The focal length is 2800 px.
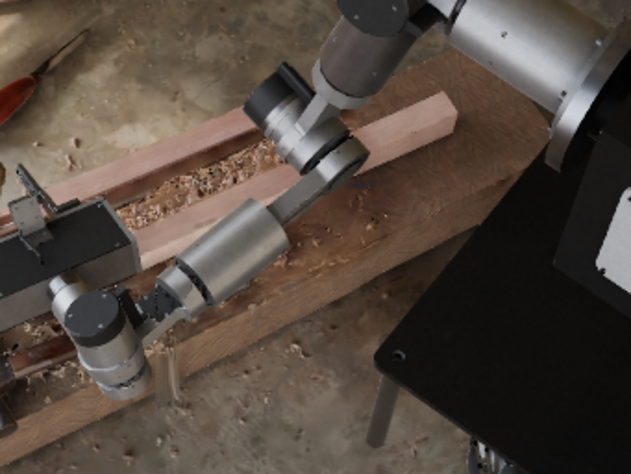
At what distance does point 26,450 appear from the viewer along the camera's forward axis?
2811 mm

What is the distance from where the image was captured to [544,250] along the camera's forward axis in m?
2.601

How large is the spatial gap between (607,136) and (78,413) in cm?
82.6

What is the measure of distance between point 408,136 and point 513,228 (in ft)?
1.017

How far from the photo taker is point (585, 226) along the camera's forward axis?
2287 millimetres

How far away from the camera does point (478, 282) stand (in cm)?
257.9

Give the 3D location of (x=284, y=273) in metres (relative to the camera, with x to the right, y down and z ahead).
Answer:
(-0.032, 0.037, 2.841)

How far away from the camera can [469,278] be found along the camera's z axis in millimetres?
2580

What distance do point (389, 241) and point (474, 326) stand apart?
0.347 metres

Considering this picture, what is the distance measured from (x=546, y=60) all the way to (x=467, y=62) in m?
0.731

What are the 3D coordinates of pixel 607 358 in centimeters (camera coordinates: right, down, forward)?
(26.5, 11.0, 255.5)

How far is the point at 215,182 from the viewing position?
288.9 cm

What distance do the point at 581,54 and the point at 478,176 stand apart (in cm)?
67.3

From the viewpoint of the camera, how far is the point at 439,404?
2.518 metres

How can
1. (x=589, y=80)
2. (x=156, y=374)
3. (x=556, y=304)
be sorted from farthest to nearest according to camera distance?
(x=156, y=374) > (x=556, y=304) > (x=589, y=80)

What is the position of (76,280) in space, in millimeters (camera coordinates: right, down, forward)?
(-225, 41, 2632)

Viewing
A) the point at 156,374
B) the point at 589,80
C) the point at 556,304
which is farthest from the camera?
the point at 156,374

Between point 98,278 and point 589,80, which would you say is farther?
point 98,278

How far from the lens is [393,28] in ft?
7.512

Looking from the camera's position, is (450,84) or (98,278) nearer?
(98,278)

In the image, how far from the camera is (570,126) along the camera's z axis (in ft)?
7.308

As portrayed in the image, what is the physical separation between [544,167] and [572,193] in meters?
0.036
